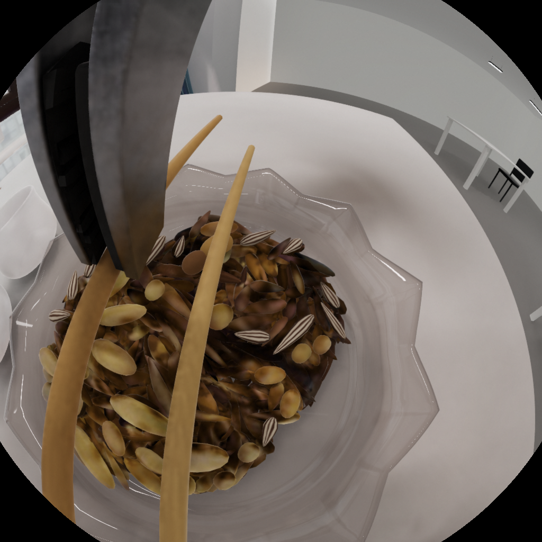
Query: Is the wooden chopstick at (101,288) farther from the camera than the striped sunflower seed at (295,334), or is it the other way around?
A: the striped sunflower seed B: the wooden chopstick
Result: A
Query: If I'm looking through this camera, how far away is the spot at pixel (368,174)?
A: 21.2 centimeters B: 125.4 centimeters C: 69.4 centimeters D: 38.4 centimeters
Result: A
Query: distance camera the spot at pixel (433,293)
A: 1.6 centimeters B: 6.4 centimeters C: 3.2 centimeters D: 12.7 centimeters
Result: D
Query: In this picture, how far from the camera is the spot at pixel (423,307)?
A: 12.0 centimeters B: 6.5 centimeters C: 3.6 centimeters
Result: A
